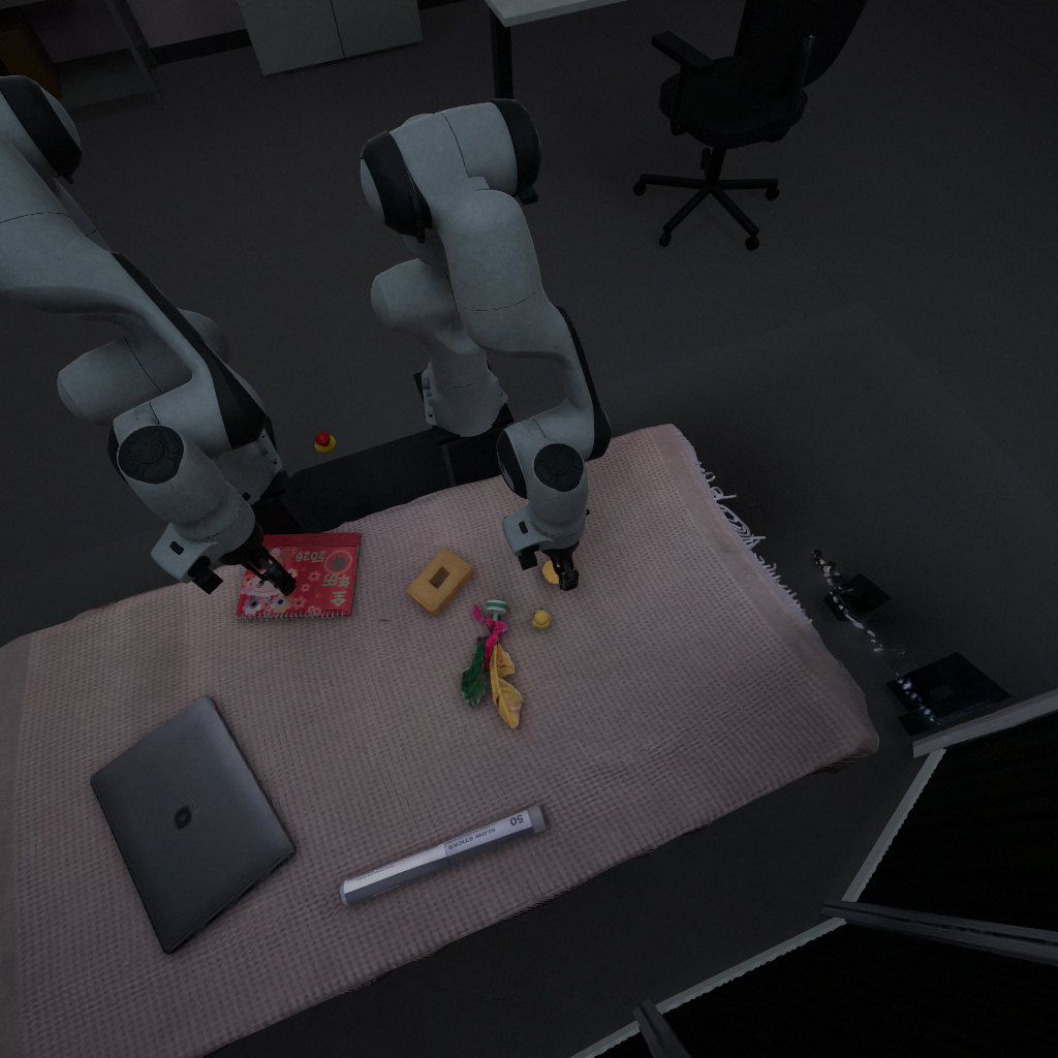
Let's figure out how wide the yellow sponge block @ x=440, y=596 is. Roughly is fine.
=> around 0.08 metres
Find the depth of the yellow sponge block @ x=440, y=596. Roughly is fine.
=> around 1.13 metres
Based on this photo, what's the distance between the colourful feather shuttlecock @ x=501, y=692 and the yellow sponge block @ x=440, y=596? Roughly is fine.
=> around 0.21 metres
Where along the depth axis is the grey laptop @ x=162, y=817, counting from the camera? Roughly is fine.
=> around 0.97 metres
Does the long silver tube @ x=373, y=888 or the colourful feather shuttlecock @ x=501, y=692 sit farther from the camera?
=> the colourful feather shuttlecock
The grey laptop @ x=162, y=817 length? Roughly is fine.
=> around 0.31 metres
